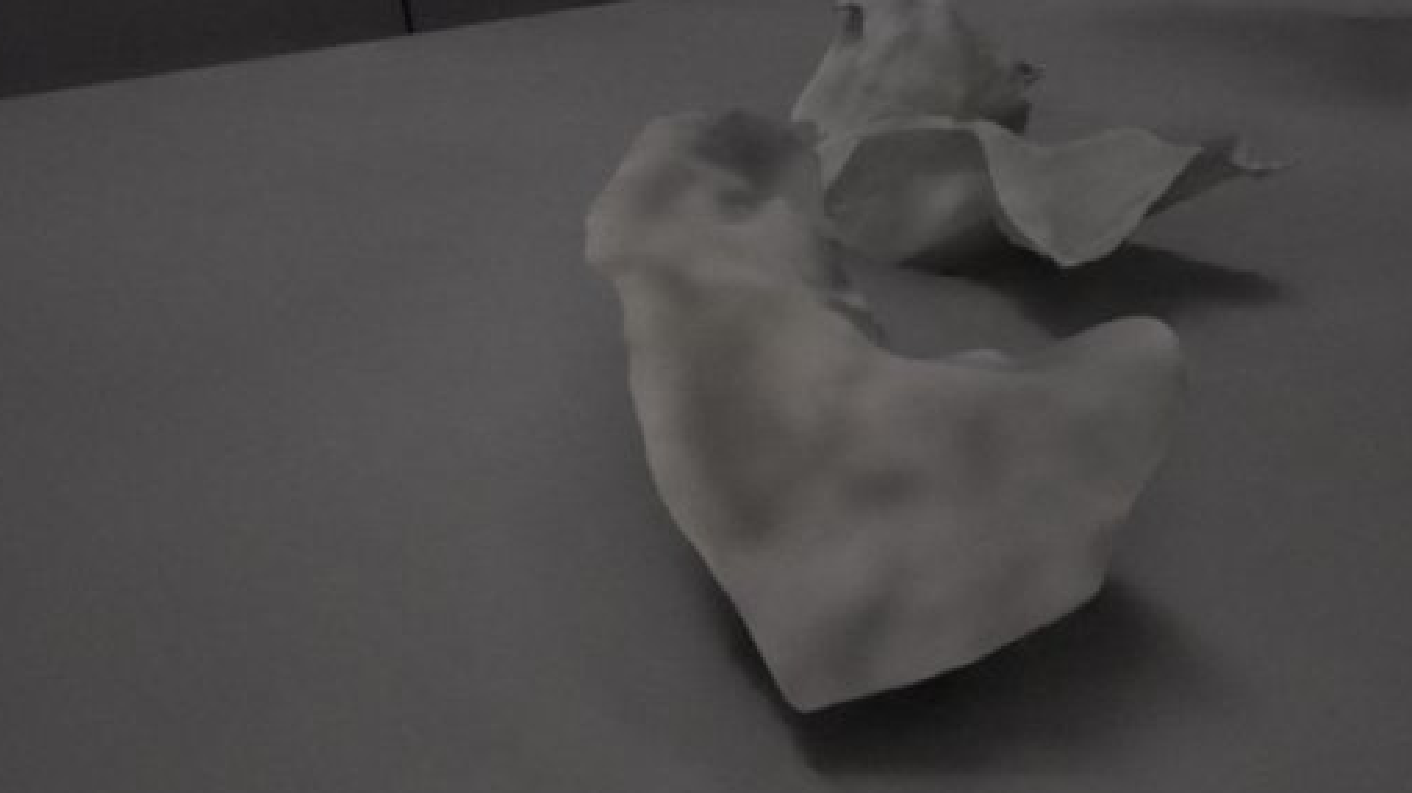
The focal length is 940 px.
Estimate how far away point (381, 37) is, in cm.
38.0
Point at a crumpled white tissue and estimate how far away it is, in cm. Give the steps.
Position in the image: (850, 528)
Edges: (624, 330), (1103, 579)
Size in pixels = sqrt((1103 - 624)**2 + (579 - 330)**2) = 540 px
True size ~ 4.2 cm
Distance from the camera = focal length * true size / size in pixels = 940 * 4.2 / 540 = 7.3 cm
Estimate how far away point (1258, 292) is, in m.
0.139
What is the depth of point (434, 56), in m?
0.338
